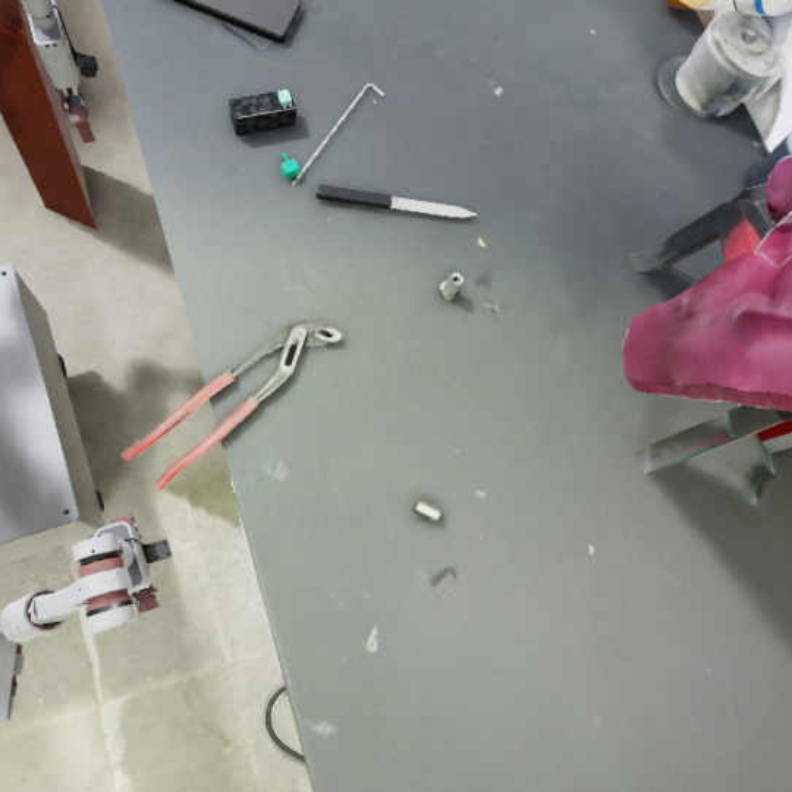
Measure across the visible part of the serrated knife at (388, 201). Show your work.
Actual span ≈ 19.6 cm
Endpoints: (317, 190), (476, 215)
Span in pixels = sqrt((476 - 317)^2 + (215 - 190)^2) = 161 px
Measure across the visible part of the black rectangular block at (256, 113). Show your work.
Actual span ≈ 7.9 cm
Endpoints: (230, 118), (296, 106)
Span in pixels = sqrt((296 - 230)^2 + (118 - 106)^2) = 67 px
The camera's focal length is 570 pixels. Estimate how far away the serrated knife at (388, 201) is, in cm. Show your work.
Distance from the camera = focal length * actual span / span in pixels = 570 * 19.6 / 161 = 69.4 cm
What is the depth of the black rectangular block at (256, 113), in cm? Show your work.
Distance from the camera = focal length * actual span / span in pixels = 570 * 7.9 / 67 = 67.2 cm
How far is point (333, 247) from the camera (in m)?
0.67
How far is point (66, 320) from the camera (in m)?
1.57
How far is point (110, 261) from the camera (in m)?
1.62
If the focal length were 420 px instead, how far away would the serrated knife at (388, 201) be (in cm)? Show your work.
Distance from the camera = focal length * actual span / span in pixels = 420 * 19.6 / 161 = 51.1 cm
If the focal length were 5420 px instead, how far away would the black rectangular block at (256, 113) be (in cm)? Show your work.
Distance from the camera = focal length * actual span / span in pixels = 5420 * 7.9 / 67 = 639.1 cm
